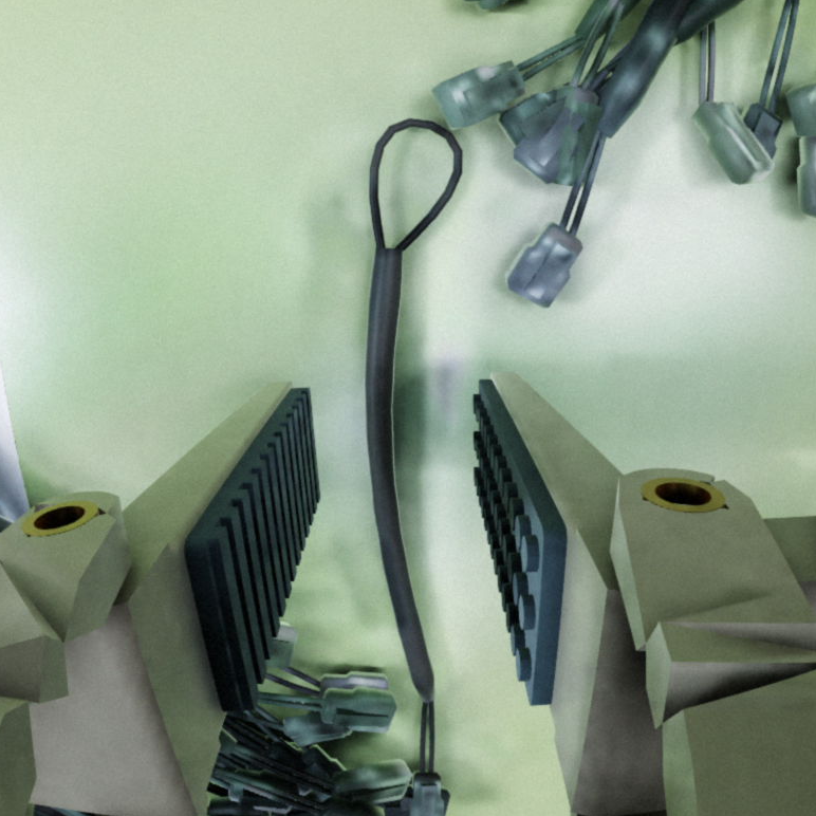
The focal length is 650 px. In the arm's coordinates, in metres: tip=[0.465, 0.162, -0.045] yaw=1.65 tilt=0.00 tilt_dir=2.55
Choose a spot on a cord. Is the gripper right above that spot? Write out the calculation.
Cord: pixel (377, 318)
Spot straight below the gripper: (396, 402)
Offset right in the picture: about -0.003 m
Offset up in the picture: about 0.017 m
Picture right, in the arm's axes = (cos(yaw), sin(yaw)) = (cos(1.65), sin(1.65)) = (-0.079, 0.997)
Picture up, in the arm's axes = (-sin(yaw), cos(yaw)) = (-0.997, -0.079)
Move = offset right * picture right + offset up * picture up = -0.003 * (-0.079, 0.997) + 0.017 * (-0.997, -0.079) = (-0.017, -0.004) m
Goal = tip + move = (0.465, 0.162) + (-0.017, -0.004) = (0.448, 0.158) m
Distance to move = sqrt((-0.017)^2 + (-0.004)^2) = 0.017 m
Lined up (within 0.02 m)? 0.017 < 0.02, so yes
